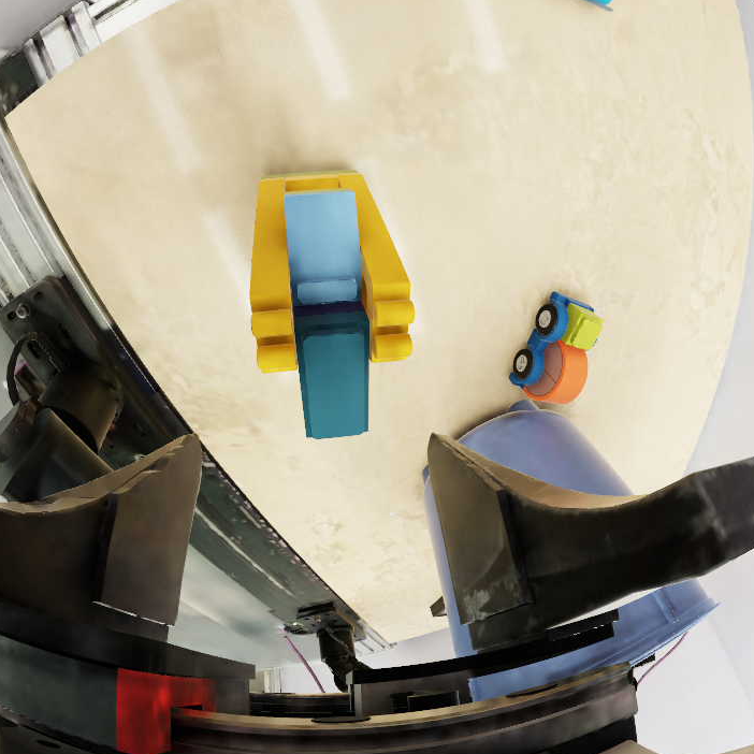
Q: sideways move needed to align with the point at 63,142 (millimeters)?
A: 175 left
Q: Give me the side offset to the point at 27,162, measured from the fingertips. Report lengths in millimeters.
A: 211 left
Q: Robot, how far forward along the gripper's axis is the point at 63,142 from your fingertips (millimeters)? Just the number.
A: 184
